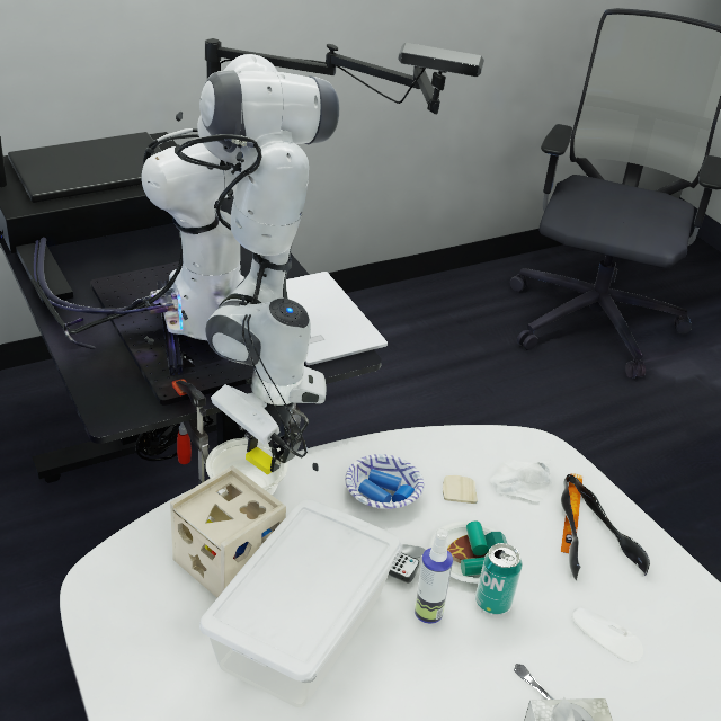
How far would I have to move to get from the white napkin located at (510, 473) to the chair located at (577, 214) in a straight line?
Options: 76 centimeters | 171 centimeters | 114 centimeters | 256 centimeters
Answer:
171 centimeters
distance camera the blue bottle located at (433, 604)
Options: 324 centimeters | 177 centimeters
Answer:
177 centimeters
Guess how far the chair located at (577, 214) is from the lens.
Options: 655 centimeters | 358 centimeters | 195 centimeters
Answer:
358 centimeters
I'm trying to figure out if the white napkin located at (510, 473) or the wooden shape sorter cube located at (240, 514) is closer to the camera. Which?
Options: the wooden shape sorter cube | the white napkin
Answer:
the wooden shape sorter cube
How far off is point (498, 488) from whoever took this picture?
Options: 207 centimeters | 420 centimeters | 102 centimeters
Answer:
207 centimeters
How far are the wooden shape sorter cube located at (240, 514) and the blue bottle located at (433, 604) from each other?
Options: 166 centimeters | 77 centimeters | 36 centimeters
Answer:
36 centimeters
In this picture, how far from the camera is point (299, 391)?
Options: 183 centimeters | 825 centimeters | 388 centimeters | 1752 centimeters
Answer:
183 centimeters
